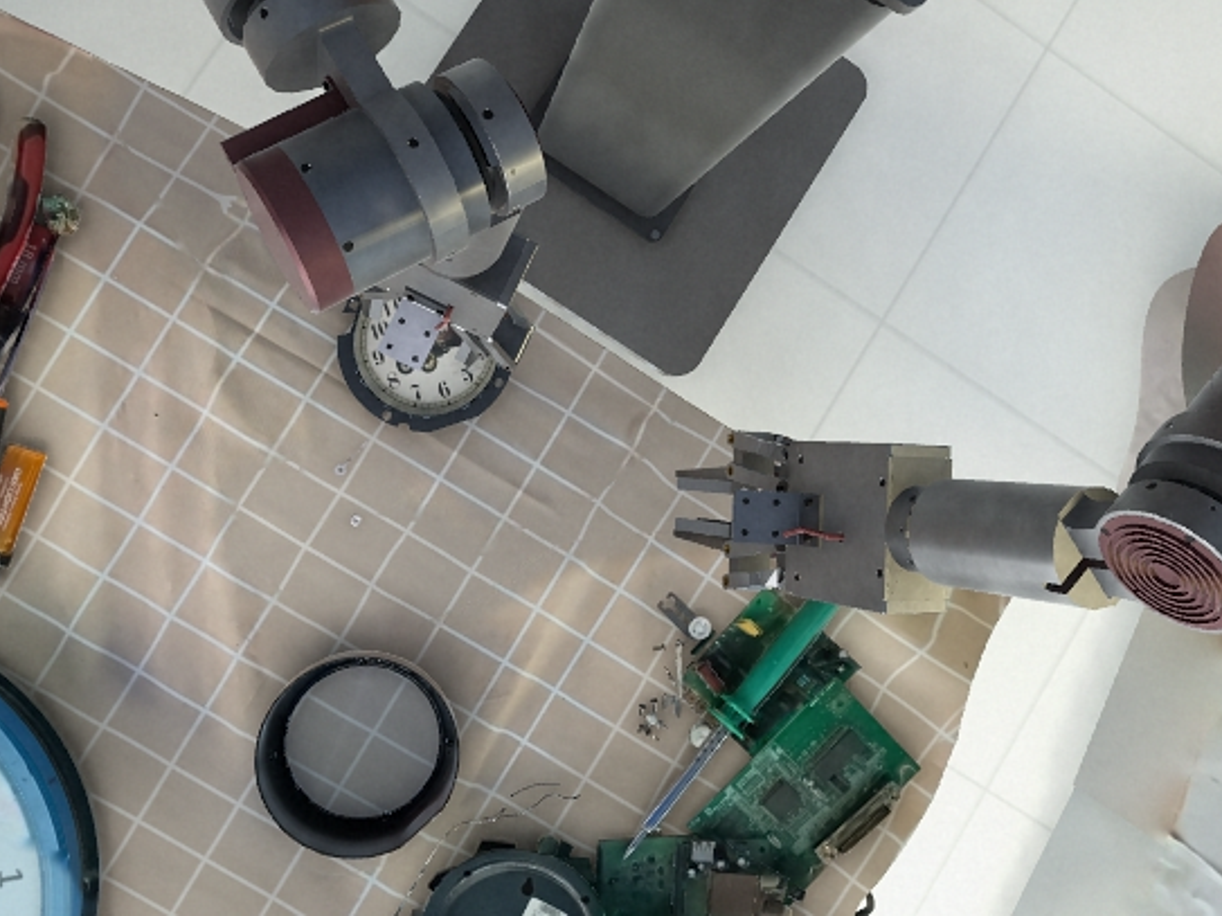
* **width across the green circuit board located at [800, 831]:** 9.5 centimeters
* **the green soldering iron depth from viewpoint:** 93.9 centimeters
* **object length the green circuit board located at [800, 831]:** 13.3 centimeters
